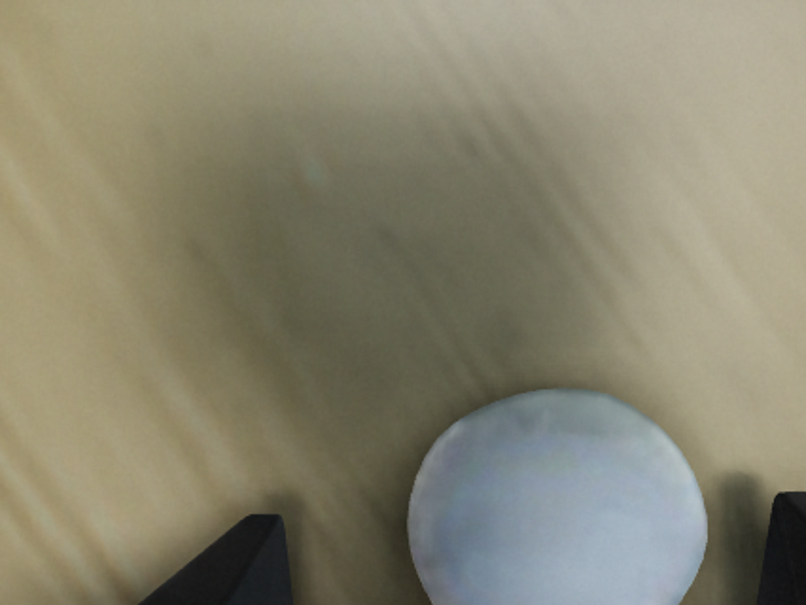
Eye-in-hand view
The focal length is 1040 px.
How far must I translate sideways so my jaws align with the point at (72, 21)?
4.1 centimeters to the left
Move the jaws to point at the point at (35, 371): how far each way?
4.6 centimeters to the left, then 0.9 centimeters up
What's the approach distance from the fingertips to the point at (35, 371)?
1.6 centimeters
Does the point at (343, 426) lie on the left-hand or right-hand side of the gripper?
left
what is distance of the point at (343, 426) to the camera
9.9 centimeters
